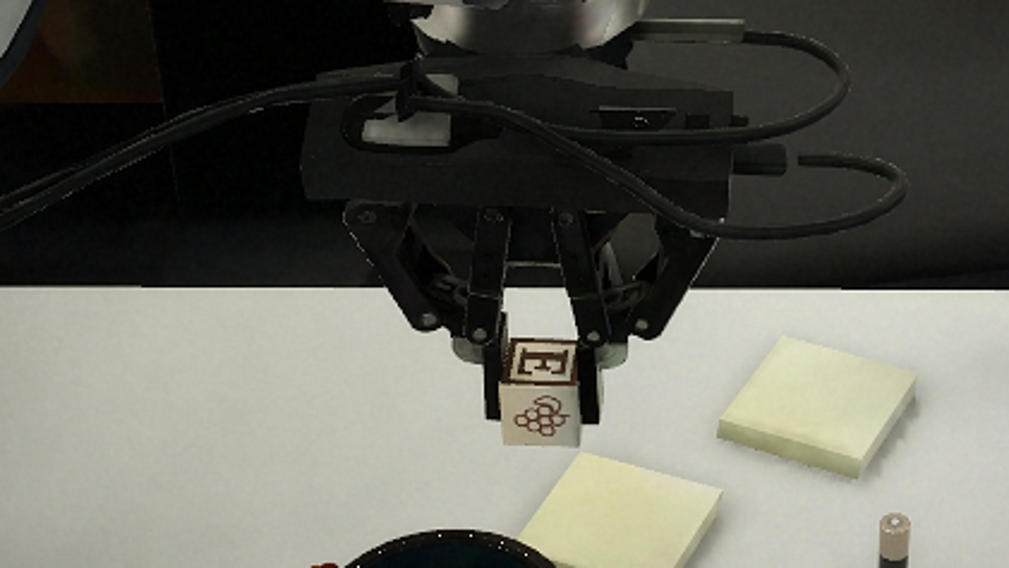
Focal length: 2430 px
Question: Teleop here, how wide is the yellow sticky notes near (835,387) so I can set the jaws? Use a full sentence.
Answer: The real-world width of the yellow sticky notes near (835,387) is close to 7.9 cm.

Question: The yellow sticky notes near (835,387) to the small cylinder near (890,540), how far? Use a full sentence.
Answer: From the yellow sticky notes near (835,387) to the small cylinder near (890,540) it is 15.6 cm.

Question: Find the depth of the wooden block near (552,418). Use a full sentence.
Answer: The camera is separated from the wooden block near (552,418) by 90.6 cm.

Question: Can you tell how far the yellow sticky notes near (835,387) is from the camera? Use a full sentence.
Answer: The camera is separated from the yellow sticky notes near (835,387) by 122.1 cm.

